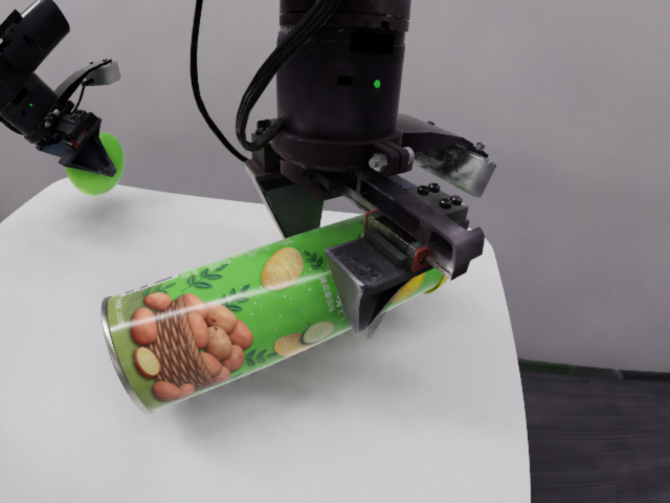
The point at 217,14 appears at a camera distance of 55.8 centimetres.
Out of the point at 613,296 and the point at 179,436, closest to the camera is the point at 179,436.
Between the point at 268,79 and the point at 244,396, the nearer to the camera turns out to be the point at 268,79.
The z-distance from the camera to the point at 121,224 is 36.6 centimetres.
From where the picture was taken, the point at 191,190 is about 85.1 centimetres away.
Measured in 3D, the distance from the point at 268,79 to the point at 191,190 is 83.5 centimetres.
